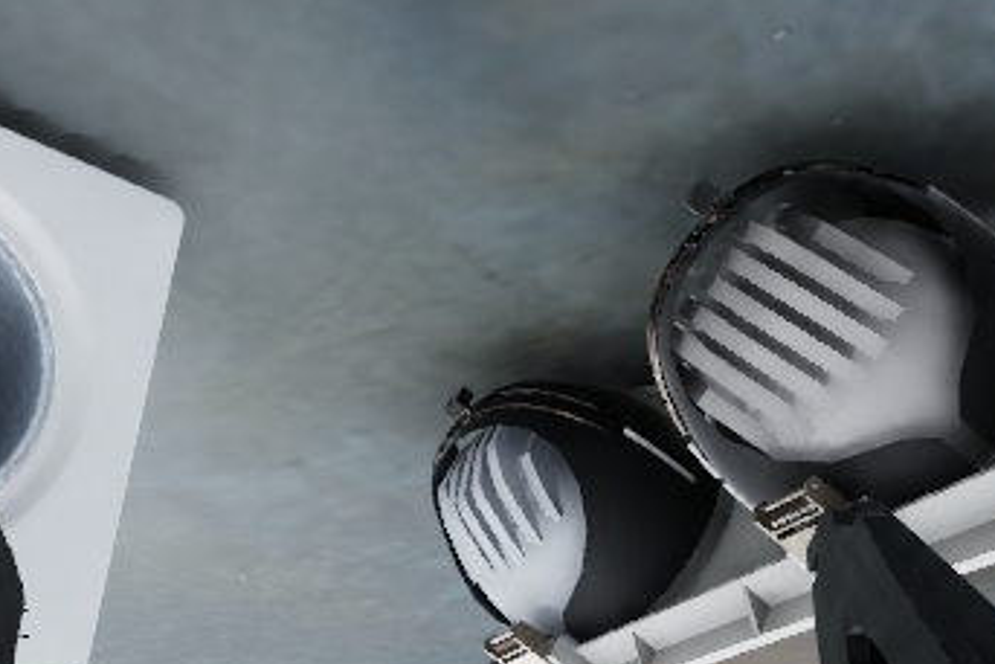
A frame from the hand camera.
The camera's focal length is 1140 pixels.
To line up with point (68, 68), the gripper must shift left.
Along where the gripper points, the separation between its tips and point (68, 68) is 18.6 centimetres.
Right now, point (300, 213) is 23.4 centimetres from the gripper tips.
